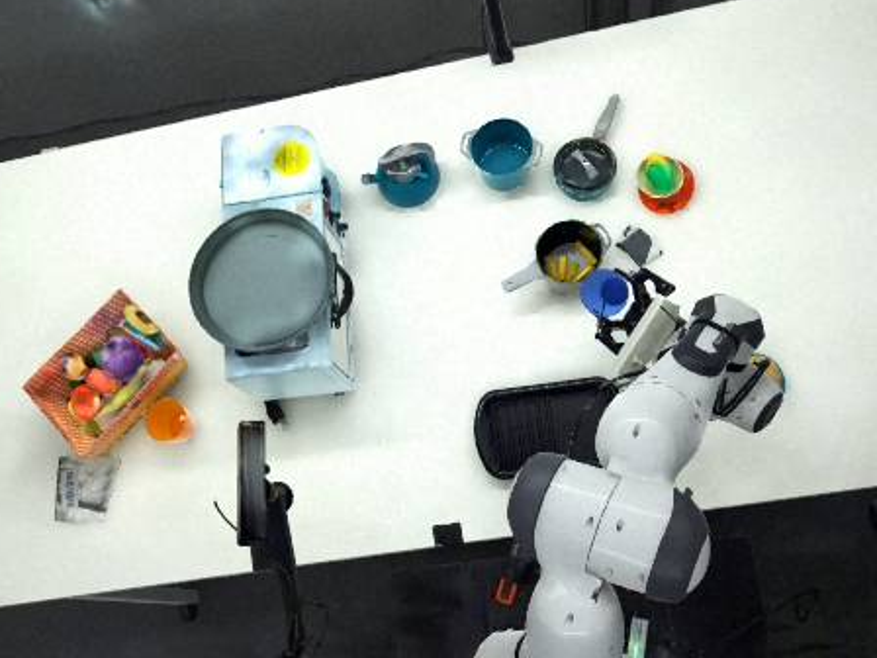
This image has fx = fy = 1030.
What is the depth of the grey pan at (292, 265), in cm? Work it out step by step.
Actual span ≈ 25.1 cm
Edge pixels: (207, 333), (314, 226)
Span in the image = sqrt((314 - 207)^2 + (333 - 226)^2) = 151 px
Depth = focal length * actual span / span in the image = 1030 * 25.1 / 151 = 171.2 cm
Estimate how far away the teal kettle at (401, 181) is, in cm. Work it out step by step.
Actual span ≈ 13.8 cm
Edge pixels: (383, 199), (434, 149)
Span in the image = sqrt((434 - 383)^2 + (199 - 149)^2) = 71 px
Depth = focal length * actual span / span in the image = 1030 * 13.8 / 71 = 200.2 cm
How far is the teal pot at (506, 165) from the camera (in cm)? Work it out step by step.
Actual span ≈ 12.6 cm
Edge pixels: (478, 129), (527, 178)
Span in the image = sqrt((527 - 478)^2 + (178 - 129)^2) = 69 px
Depth = focal length * actual span / span in the image = 1030 * 12.6 / 69 = 188.1 cm
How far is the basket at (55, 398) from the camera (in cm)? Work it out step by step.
Actual span ≈ 26.0 cm
Edge pixels: (56, 427), (157, 325)
Span in the image = sqrt((157 - 56)^2 + (427 - 325)^2) = 144 px
Depth = focal length * actual span / span in the image = 1030 * 26.0 / 144 = 186.0 cm
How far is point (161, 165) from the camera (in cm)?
208.7
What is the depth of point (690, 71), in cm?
190.7
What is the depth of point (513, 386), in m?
1.794
